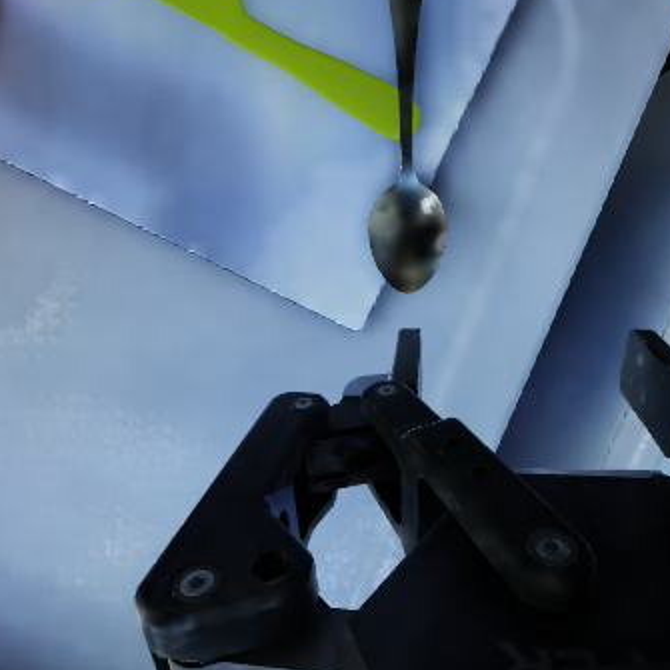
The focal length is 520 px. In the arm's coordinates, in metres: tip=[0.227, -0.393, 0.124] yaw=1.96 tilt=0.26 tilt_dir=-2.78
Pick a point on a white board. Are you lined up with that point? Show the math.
White board: at (243, 201)
Going straight down, the gripper lands at: (484, 316)
Error right in the image ≈ -0.117 m
Error up in the image ≈ 0.055 m
Image right, in the arm's axes = (cos(yaw), sin(yaw)) = (cos(1.96), sin(1.96)) = (-0.379, 0.925)
Image up, in the arm's axes = (-sin(yaw), cos(yaw)) = (-0.925, -0.379)
Move = error right × image right + error up × image up = -0.117 × (-0.379, 0.925) + 0.055 × (-0.925, -0.379) = (-0.007, -0.129) m
New position = tip + move = (0.227, -0.393) + (-0.007, -0.129) = (0.220, -0.522) m
Distance to move = √((-0.007)² + (-0.129)²) = 0.129 m
Lined up (within 0.02 m)? 0.129 ≥ 0.02, so no
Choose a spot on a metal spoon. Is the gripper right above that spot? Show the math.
Metal spoon: at (419, 245)
Going straight down, the gripper lands at: (484, 316)
Error right in the image ≈ -0.033 m
Error up in the image ≈ 0.034 m
Image right, in the arm's axes = (cos(yaw), sin(yaw)) = (cos(1.96), sin(1.96)) = (-0.379, 0.925)
Image up, in the arm's axes = (-sin(yaw), cos(yaw)) = (-0.925, -0.379)
Move = error right × image right + error up × image up = -0.033 × (-0.379, 0.925) + 0.034 × (-0.925, -0.379) = (-0.019, -0.043) m
New position = tip + move = (0.227, -0.393) + (-0.019, -0.043) = (0.208, -0.436) m
Distance to move = √((-0.019)² + (-0.043)²) = 0.047 m
Lined up (within 0.02 m)? 0.047 ≥ 0.02, so no
